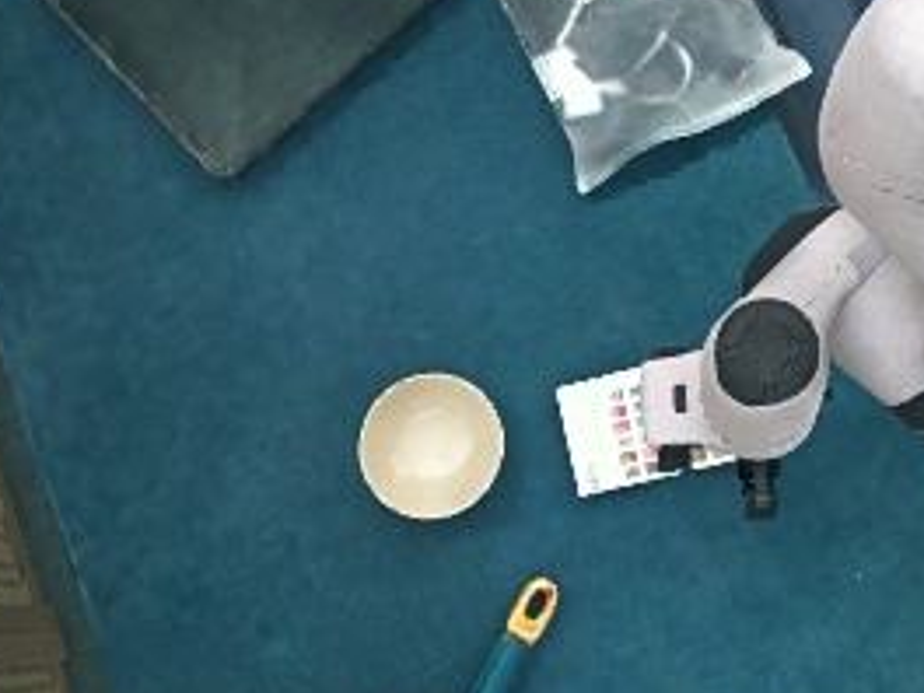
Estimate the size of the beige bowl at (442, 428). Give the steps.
Physical span ≈ 11.9 cm
Edges: (432, 374), (432, 518)
Span in the image = 518 − 374 = 144 px
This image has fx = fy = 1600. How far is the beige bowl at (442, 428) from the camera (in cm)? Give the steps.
Distance from the camera = focal length × physical span ÷ span in the image = 1600 × 11.9 ÷ 144 = 132.2 cm
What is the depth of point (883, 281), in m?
1.075
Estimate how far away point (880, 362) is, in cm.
107.3
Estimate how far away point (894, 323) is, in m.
1.067
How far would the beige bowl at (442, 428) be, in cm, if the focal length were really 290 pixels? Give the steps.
Distance from the camera = focal length × physical span ÷ span in the image = 290 × 11.9 ÷ 144 = 24.0 cm
